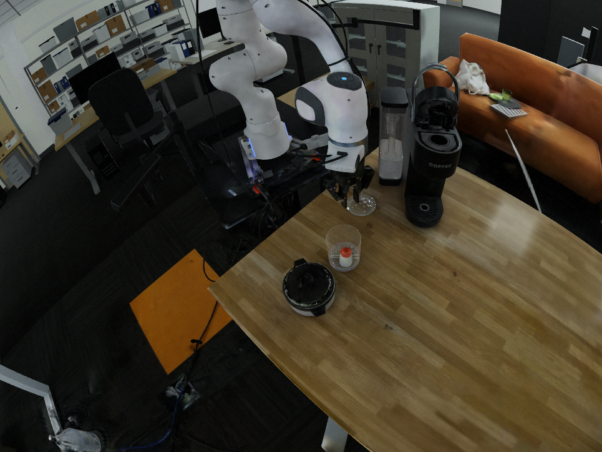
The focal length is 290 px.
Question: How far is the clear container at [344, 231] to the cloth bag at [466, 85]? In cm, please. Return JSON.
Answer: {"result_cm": 207.0}

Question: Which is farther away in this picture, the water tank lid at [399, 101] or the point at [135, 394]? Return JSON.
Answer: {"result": "point at [135, 394]"}

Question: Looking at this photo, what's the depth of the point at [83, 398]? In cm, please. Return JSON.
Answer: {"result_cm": 119.4}

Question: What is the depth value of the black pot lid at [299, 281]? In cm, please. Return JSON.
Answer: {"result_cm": 66.4}

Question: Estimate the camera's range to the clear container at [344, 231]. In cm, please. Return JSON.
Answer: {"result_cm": 74.5}

